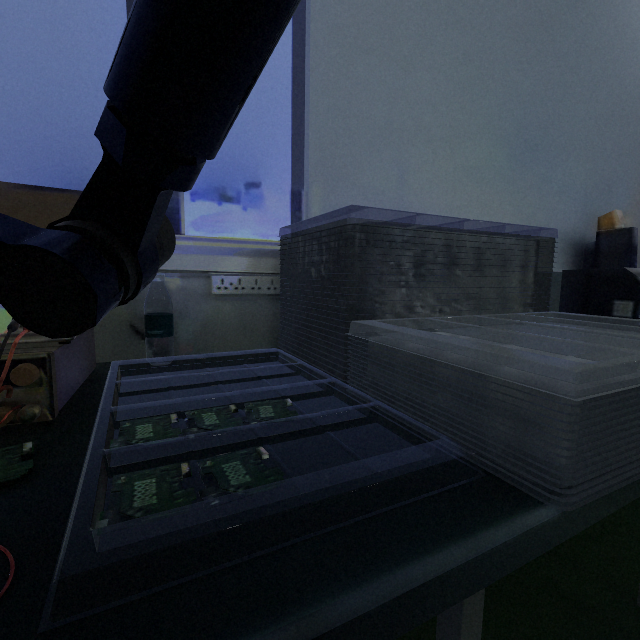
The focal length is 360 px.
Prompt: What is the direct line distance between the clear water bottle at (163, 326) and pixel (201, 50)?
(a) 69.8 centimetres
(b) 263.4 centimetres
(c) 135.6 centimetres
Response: a

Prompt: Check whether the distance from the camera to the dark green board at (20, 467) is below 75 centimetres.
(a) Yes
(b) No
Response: a

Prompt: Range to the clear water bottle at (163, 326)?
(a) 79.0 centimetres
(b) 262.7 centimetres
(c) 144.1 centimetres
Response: a

